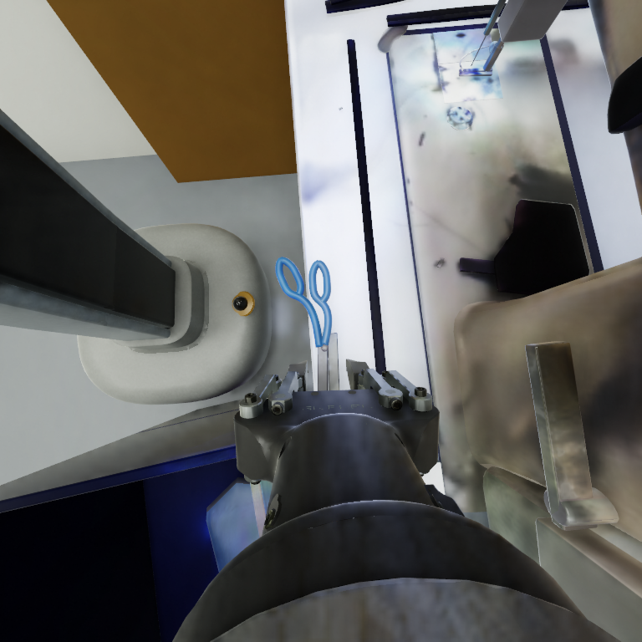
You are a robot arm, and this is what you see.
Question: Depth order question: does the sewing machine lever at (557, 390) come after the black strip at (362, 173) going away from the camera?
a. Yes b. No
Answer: b. No

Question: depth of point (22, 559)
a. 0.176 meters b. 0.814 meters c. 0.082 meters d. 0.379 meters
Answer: d. 0.379 meters

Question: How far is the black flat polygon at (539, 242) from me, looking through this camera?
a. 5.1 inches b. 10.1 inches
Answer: b. 10.1 inches

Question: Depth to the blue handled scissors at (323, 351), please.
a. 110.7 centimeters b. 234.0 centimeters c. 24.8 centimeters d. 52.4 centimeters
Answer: c. 24.8 centimeters

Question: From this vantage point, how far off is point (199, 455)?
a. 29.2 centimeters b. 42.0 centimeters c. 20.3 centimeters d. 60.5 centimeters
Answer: a. 29.2 centimeters

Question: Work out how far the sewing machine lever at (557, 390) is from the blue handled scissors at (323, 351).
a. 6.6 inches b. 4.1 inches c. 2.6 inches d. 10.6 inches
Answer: a. 6.6 inches

